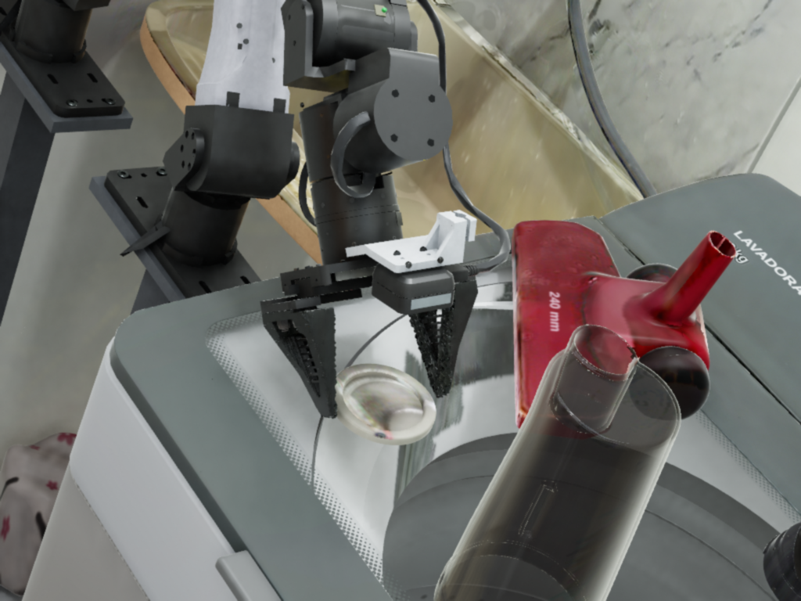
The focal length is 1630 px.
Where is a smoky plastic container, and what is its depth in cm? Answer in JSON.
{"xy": [613, 408], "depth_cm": 87.3}
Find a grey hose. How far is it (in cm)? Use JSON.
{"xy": [610, 127], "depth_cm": 167.0}
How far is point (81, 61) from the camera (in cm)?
149.5
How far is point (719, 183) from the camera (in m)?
1.42
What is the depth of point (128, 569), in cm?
110.9
